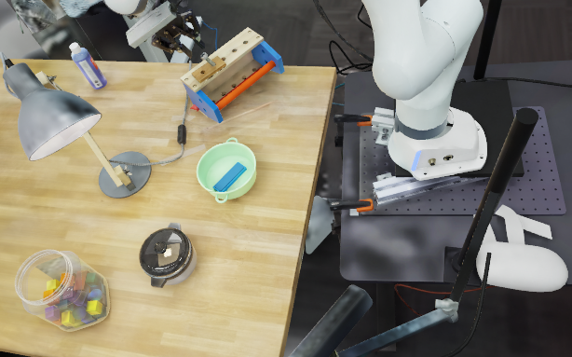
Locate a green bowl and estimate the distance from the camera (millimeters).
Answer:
(216, 160), 1360 millimeters

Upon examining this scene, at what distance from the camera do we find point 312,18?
2726 millimetres

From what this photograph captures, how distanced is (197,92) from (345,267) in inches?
23.88

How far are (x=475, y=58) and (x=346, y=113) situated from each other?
1.31 m

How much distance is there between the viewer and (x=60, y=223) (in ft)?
4.43

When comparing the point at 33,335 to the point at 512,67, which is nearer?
the point at 33,335

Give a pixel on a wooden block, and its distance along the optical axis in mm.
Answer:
[211,69], 1375 mm

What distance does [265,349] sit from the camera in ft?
3.57

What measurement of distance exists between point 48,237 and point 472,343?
138.4 centimetres

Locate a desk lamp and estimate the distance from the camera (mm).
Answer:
(44, 125), 900 mm

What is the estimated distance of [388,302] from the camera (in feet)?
5.83

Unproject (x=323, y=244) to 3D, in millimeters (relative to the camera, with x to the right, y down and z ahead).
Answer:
(150, 263, 2023)

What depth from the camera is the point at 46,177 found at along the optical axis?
56.80 inches

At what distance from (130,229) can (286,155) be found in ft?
1.46

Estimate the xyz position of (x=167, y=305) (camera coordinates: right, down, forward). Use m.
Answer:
(-0.274, 0.293, 1.179)

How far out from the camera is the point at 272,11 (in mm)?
2806

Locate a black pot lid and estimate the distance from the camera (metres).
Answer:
(160, 246), 1.156 metres

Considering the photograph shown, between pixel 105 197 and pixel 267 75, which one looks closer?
pixel 105 197

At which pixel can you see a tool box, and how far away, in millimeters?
[265,60], 1473 millimeters

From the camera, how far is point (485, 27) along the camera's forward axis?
1214mm

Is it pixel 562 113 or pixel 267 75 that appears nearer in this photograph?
pixel 562 113

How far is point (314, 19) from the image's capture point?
8.923 feet
